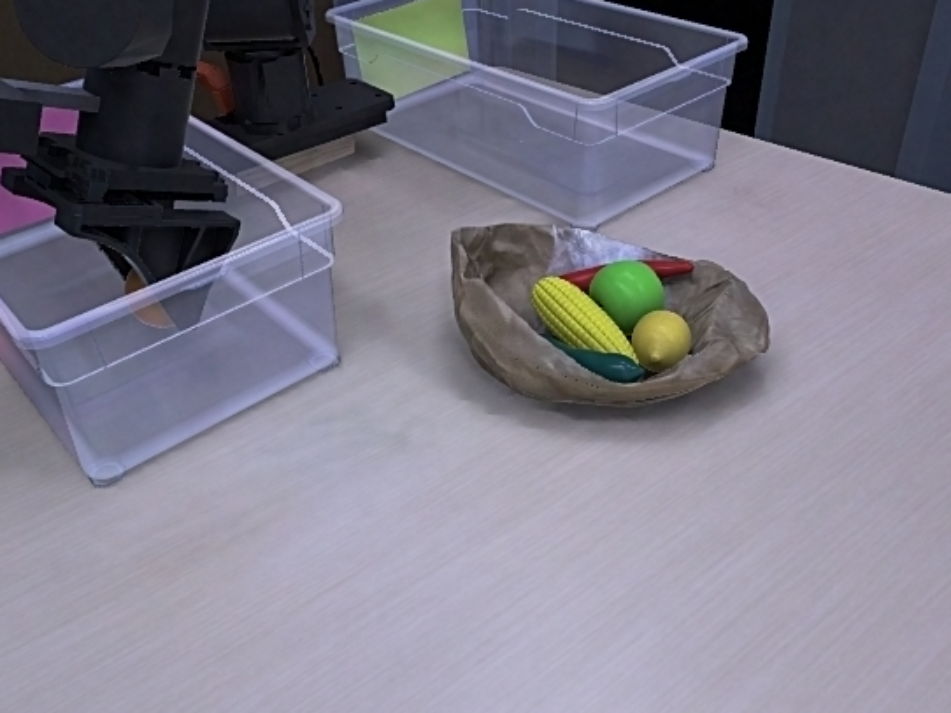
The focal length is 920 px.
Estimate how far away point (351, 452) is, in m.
0.490
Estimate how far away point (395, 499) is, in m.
0.460
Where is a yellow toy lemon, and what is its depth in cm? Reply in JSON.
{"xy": [665, 338], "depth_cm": 50.4}
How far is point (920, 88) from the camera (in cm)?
177.4
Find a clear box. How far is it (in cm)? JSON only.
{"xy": [513, 86], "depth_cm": 64.7}
